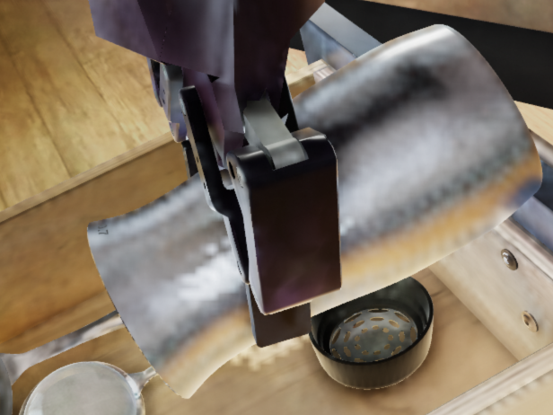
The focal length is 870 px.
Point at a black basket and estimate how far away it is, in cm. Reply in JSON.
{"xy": [417, 312], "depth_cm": 48.0}
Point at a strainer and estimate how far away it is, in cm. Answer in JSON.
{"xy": [5, 372], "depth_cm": 49.8}
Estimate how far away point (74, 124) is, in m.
1.852
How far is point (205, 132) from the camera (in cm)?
28.1
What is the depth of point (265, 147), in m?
0.245
